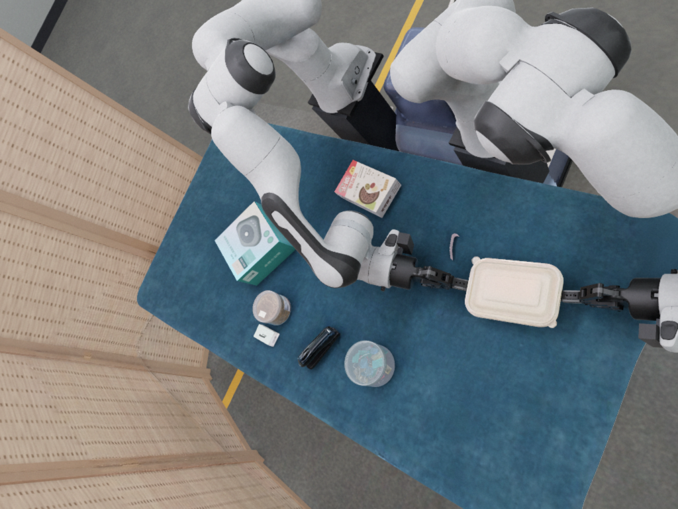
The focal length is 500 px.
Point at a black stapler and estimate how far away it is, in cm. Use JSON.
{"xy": [312, 359], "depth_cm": 126.2}
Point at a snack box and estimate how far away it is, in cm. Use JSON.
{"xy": [361, 187], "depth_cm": 131.9}
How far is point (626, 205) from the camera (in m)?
0.653
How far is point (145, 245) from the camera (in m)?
2.074
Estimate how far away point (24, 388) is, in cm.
151.8
